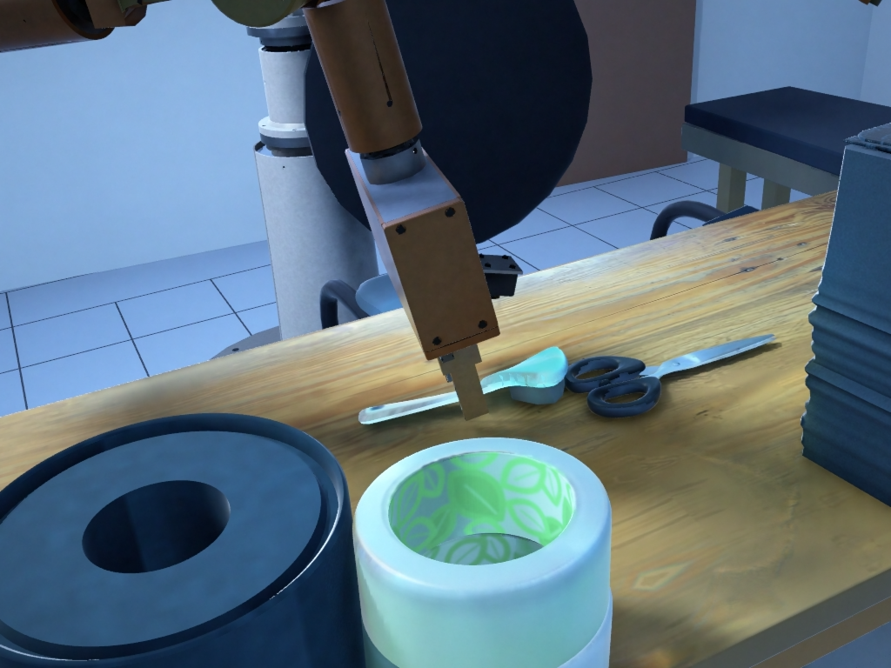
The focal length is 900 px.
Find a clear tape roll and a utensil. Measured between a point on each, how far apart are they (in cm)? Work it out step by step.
Clear tape roll: at (558, 515), depth ≈ 39.6 cm
Utensil: at (530, 383), depth ≈ 59.4 cm
Gap across the image ≈ 4.8 cm
Depth gap = 59.4 - 39.6 = 19.8 cm
Total distance = sqrt(gap across the image^2 + depth gap^2) = sqrt(4.8^2 + 19.8^2) = 20.4 cm
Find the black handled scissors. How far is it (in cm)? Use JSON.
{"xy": [609, 380], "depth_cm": 61.3}
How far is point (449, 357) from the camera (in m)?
0.500
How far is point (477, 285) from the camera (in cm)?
48.2
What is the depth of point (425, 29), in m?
1.161
